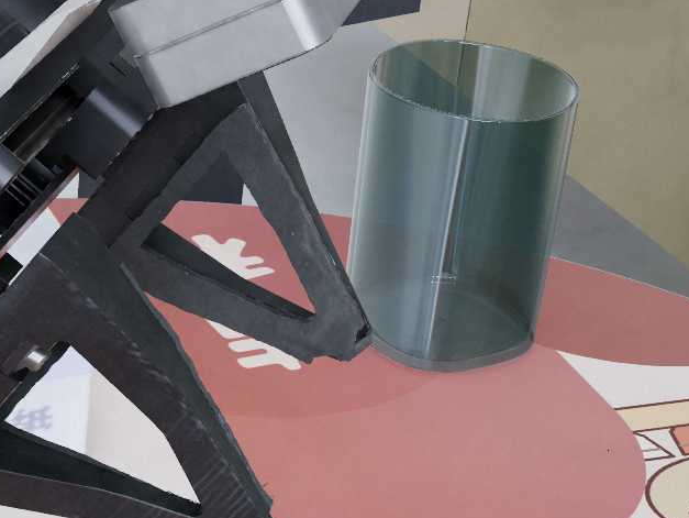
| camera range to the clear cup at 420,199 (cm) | 71.0 |
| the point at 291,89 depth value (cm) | 222.4 |
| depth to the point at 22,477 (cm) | 46.5 |
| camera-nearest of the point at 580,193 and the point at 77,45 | point at 77,45 |
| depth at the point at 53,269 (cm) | 43.3 |
